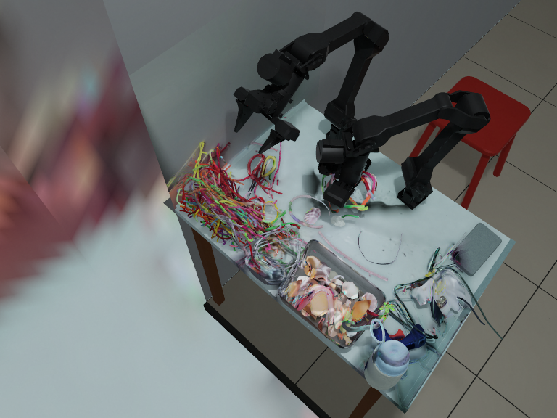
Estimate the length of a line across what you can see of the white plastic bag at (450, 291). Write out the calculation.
True span ≈ 8.4 cm
Edges: (435, 299), (463, 285)
Span in the image = √((463 − 435)² + (299 − 285)²) = 31 px
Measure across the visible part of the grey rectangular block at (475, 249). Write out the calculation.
True span ≈ 7.9 cm
Edges: (464, 239), (487, 259)
Span in the image = √((487 − 464)² + (259 − 239)²) = 30 px
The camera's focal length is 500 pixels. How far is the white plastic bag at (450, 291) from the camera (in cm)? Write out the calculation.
Distance = focal length × true span ÷ span in the image = 500 × 8.4 ÷ 31 = 135.5 cm
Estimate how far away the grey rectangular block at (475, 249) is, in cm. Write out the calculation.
Distance = focal length × true span ÷ span in the image = 500 × 7.9 ÷ 30 = 131.7 cm
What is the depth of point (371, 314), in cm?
124.5
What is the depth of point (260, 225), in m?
1.374
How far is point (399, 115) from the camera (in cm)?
116.6
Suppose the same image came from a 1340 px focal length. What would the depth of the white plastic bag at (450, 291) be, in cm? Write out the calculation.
Distance = focal length × true span ÷ span in the image = 1340 × 8.4 ÷ 31 = 363.1 cm
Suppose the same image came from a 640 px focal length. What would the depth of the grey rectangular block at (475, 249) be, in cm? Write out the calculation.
Distance = focal length × true span ÷ span in the image = 640 × 7.9 ÷ 30 = 168.5 cm
